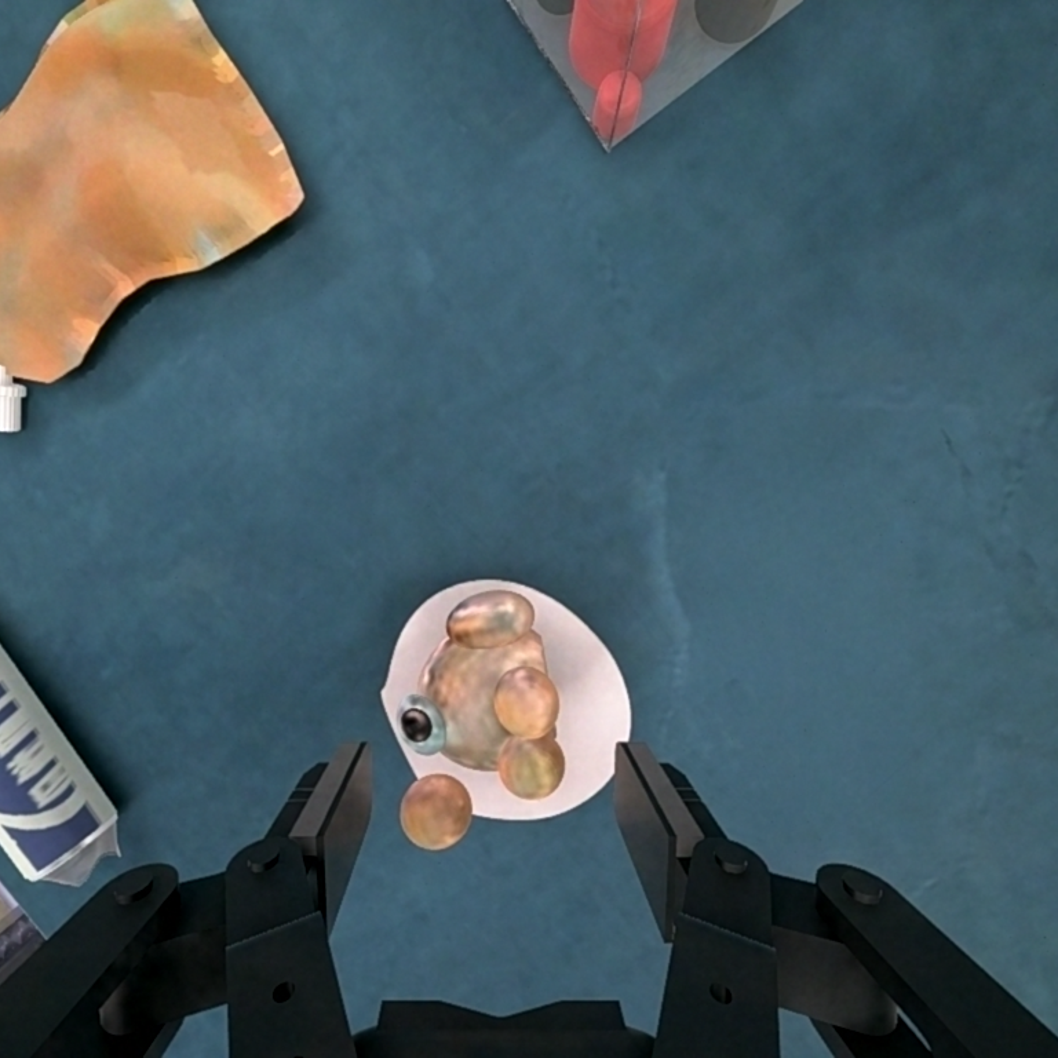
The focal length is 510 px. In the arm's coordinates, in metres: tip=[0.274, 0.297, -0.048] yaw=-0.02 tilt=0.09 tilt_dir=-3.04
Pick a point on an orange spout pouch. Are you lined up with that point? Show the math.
Orange spout pouch: at (116, 119)
Spot straight below the gripper: (496, 749)
Error right in the image: about -0.136 m
Error up in the image: about 0.199 m
Image right, in the arm's axes = (cos(yaw), sin(yaw)) = (cos(-0.02), sin(-0.02)) = (1.000, -0.020)
Image up, in the arm's axes = (-sin(yaw), cos(yaw)) = (0.020, 1.000)
Move = error right * image right + error up * image up = -0.136 * (1.000, -0.020) + 0.199 * (0.020, 1.000) = (-0.132, 0.202) m
Goal = tip + move = (0.274, 0.297) + (-0.132, 0.202) = (0.142, 0.499) m
Distance to move = sqrt((-0.132)^2 + 0.202^2) = 0.241 m
Lined up (within 0.02 m)? 0.241 >= 0.02, so no
